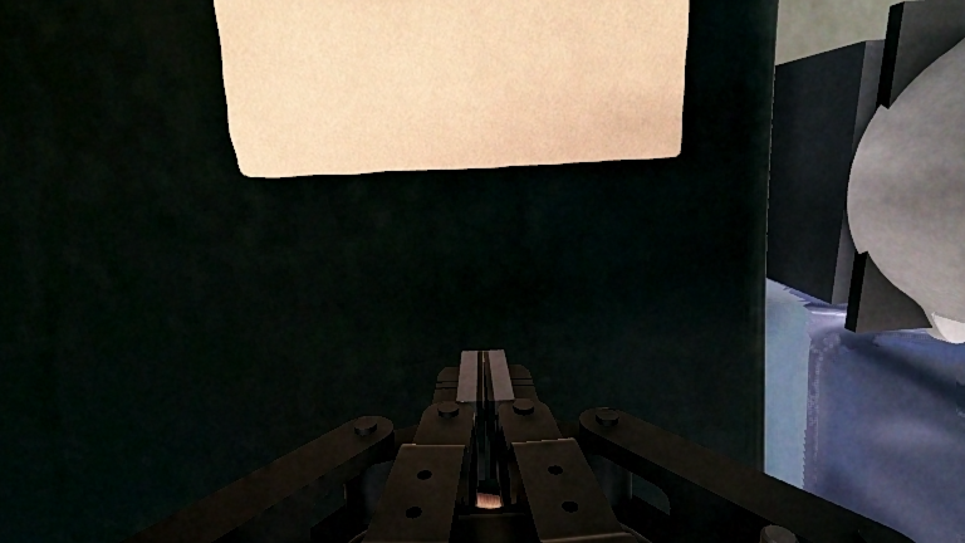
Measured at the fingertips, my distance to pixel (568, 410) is fifteen centimetres.
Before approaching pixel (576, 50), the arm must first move five centimetres right and twelve centimetres up.
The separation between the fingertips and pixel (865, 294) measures twenty-four centimetres.
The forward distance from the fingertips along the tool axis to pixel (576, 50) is ten centimetres.
